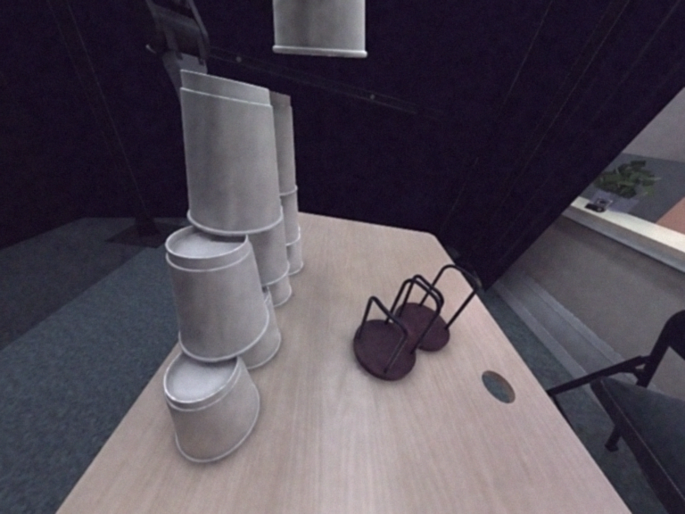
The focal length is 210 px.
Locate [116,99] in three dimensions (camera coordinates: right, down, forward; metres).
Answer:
(-1.350, -0.940, 1.269)

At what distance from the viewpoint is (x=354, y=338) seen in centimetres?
36.3

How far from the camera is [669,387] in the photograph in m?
0.88

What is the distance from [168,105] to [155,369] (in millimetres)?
1538

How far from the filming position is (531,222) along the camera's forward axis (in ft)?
4.32

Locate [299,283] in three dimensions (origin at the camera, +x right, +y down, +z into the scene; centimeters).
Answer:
(-9.5, 5.8, 46.9)

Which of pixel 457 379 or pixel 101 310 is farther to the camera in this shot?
pixel 101 310

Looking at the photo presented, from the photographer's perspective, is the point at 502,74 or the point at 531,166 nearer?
the point at 502,74

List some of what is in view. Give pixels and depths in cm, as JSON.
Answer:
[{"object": "cup holder", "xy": [418, 321], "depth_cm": 41.8}]

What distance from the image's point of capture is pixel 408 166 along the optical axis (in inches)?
61.50

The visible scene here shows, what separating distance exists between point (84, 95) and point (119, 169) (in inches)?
17.58

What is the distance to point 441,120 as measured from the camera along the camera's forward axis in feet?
4.56

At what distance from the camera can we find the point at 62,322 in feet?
3.06

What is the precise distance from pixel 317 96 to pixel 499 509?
189.3 cm

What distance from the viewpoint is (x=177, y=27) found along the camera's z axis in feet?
1.27

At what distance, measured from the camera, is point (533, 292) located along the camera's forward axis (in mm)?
1419

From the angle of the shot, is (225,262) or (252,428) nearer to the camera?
(225,262)

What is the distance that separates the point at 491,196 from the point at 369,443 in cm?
192.0
